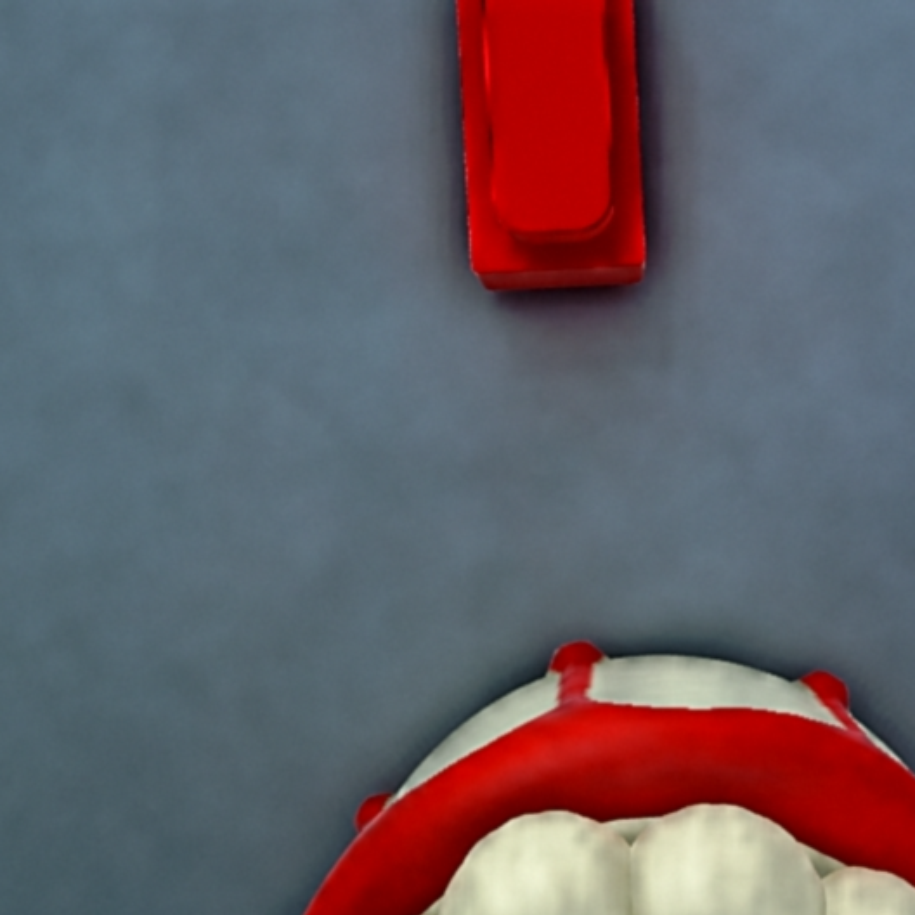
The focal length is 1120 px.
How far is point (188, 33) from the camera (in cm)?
11.1
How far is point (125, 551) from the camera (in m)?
0.11
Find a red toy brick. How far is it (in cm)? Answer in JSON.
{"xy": [564, 186], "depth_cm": 9.8}
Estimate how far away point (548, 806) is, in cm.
8.1
